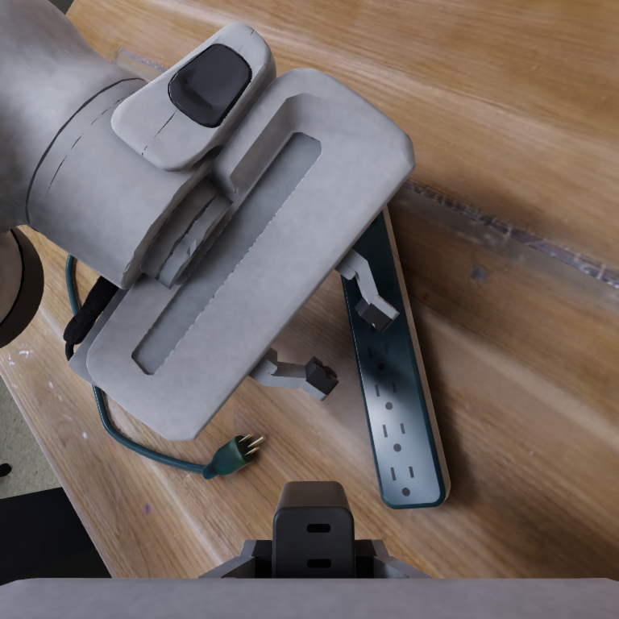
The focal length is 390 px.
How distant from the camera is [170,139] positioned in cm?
15.5

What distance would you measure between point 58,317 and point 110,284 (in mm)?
393

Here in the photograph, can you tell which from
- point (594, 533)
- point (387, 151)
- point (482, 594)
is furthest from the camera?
point (594, 533)

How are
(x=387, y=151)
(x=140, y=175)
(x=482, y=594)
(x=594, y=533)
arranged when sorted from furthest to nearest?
(x=594, y=533) → (x=387, y=151) → (x=140, y=175) → (x=482, y=594)

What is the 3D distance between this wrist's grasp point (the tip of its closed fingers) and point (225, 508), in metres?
0.218

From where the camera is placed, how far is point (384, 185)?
7.25 inches

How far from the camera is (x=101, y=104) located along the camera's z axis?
0.499 ft

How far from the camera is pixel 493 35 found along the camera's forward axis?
34.0 centimetres

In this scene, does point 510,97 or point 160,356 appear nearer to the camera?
point 160,356

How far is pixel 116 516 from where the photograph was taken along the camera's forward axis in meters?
0.409

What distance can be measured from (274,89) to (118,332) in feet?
0.442

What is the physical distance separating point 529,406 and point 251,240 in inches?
8.80

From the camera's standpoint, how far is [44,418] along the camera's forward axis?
48.9cm

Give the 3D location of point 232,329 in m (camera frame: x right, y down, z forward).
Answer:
(-0.039, 0.010, 0.199)

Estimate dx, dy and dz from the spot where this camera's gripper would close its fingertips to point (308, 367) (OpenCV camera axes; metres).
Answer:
(-0.003, -0.072, 0.062)

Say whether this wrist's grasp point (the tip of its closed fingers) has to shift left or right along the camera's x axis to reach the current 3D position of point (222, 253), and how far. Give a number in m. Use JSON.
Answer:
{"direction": "left", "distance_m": 0.044}

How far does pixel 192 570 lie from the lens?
359 millimetres

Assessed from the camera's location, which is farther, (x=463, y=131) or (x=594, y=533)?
(x=463, y=131)

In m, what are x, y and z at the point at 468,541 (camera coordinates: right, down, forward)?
(0.111, 0.161, 0.272)

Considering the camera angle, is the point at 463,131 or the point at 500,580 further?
the point at 463,131

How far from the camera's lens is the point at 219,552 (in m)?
0.351

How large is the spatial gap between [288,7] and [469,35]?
8.75 inches

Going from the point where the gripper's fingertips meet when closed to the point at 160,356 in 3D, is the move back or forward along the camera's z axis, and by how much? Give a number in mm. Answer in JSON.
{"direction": "forward", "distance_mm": 35}

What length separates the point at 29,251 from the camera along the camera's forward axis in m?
0.241

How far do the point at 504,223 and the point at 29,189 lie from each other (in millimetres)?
303

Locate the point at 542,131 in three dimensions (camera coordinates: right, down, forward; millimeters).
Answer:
(182, -139, 307)

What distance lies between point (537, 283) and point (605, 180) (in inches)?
3.43
